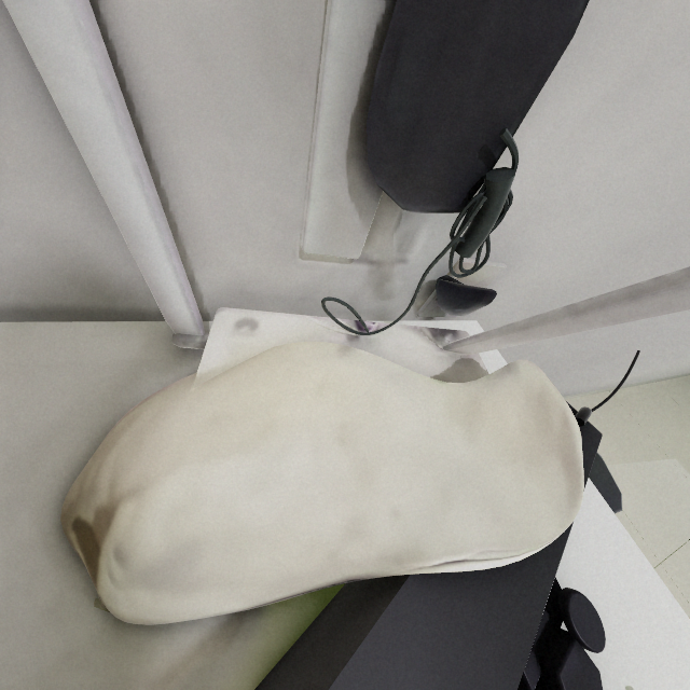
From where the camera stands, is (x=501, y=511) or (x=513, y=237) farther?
(x=513, y=237)

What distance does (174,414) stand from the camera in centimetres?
9.7

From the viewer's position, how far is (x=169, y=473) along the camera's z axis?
3.15 inches

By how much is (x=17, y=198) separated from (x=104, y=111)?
0.07 m

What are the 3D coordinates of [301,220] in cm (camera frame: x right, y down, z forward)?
(-2.5, -7.3, 12.7)

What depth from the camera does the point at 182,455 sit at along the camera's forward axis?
84 mm

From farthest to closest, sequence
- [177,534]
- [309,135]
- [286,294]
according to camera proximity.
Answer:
[286,294]
[309,135]
[177,534]

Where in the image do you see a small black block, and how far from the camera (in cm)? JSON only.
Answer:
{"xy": [472, 300], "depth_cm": 16.5}

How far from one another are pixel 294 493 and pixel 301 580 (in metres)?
0.03

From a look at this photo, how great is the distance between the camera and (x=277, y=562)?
3.08 inches

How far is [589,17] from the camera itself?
8.6cm

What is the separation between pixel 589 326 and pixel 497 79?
0.312ft

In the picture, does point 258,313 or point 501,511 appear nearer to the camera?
point 501,511

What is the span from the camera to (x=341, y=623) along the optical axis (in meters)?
0.08

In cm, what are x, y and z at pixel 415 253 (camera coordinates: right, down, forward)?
(5.4, -6.9, 16.5)

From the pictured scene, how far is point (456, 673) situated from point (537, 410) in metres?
0.11

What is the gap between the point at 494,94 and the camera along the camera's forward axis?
0.220 ft

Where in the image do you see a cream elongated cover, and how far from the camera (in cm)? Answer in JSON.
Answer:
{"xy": [208, 513], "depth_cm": 7.6}

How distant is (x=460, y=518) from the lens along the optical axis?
83mm
